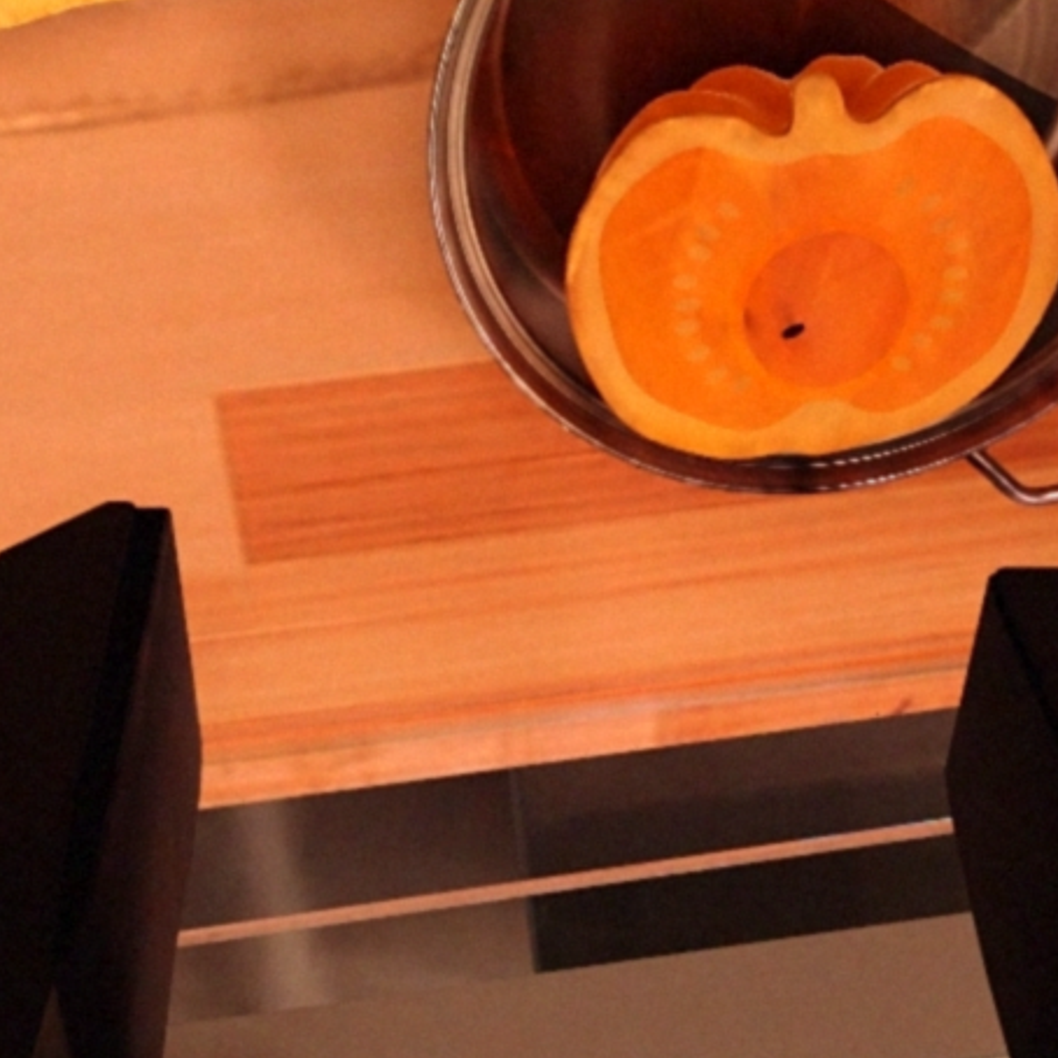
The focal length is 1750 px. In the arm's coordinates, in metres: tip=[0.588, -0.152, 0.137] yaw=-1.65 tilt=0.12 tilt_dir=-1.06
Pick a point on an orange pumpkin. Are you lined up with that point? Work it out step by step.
Orange pumpkin: pixel (863, 224)
Where the gripper would land: (461, 112)
Offset right in the picture ≈ 0.047 m
Offset up in the picture ≈ -0.014 m
Picture right, in the arm's axes = (cos(yaw), sin(yaw)) = (cos(-1.65), sin(-1.65)) = (-0.079, -0.997)
Picture up, in the arm's axes = (-sin(yaw), cos(yaw)) = (0.997, -0.079)
Move = offset right × picture right + offset up × picture up = 0.047 × (-0.079, -0.997) + (-0.014) × (0.997, -0.079) = (-0.018, -0.046) m
Target = tip + move = (0.588, -0.152) + (-0.018, -0.046) = (0.570, -0.198) m
Distance to move = √((-0.018)² + (-0.046)²) = 0.049 m
Lined up (within 0.02 m)? 0.049 ≥ 0.02, so no
